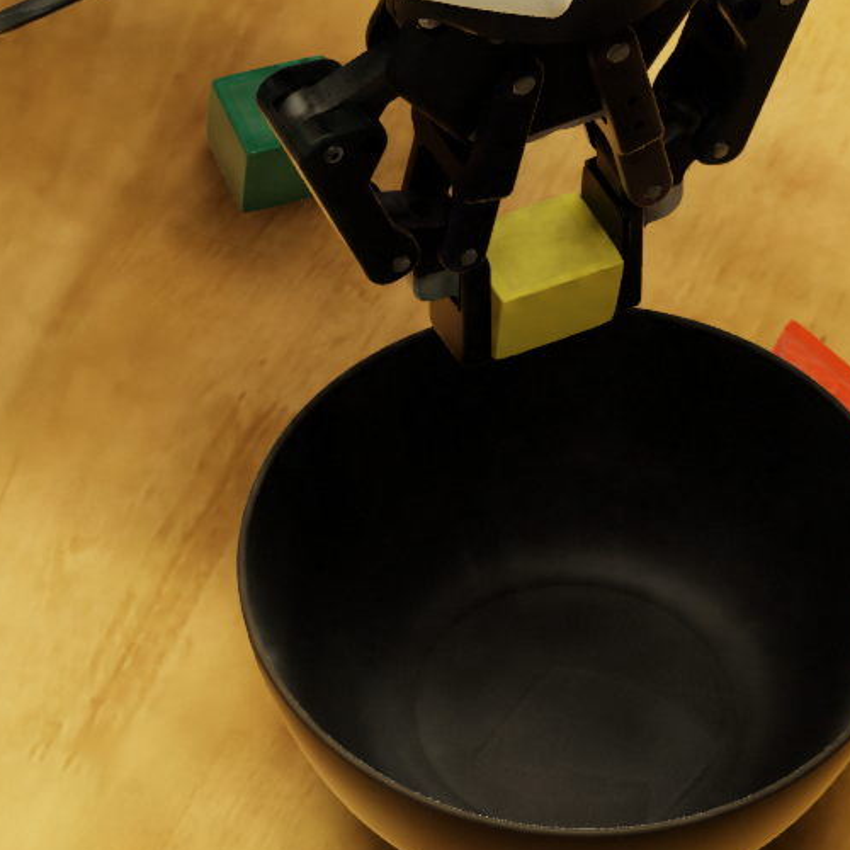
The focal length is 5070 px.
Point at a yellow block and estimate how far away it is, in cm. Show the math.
Location: (561, 260)
Edge pixels: (522, 207), (567, 336)
Size in the image = sqrt((567 - 522)^2 + (336 - 207)^2) = 137 px
Real size ≈ 3.4 cm
Depth = focal length * real size / size in the image = 5070 * 3.4 / 137 = 125.8 cm
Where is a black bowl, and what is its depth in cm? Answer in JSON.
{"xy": [672, 600], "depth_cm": 133.8}
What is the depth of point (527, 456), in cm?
134.5
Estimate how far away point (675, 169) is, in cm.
125.1
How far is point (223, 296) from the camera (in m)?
1.41
